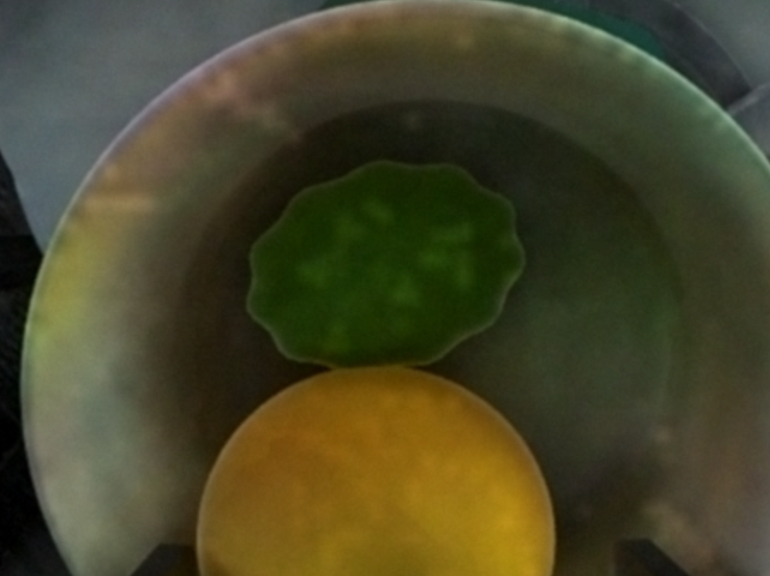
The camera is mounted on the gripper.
true width of the toy lettuce = 4.8 cm
the toy lettuce observed depth = 10.0 cm
range the toy lettuce at [414, 282] to the orange ball at [352, 487] = 3.4 cm
lens-to-orange ball distance = 8.4 cm
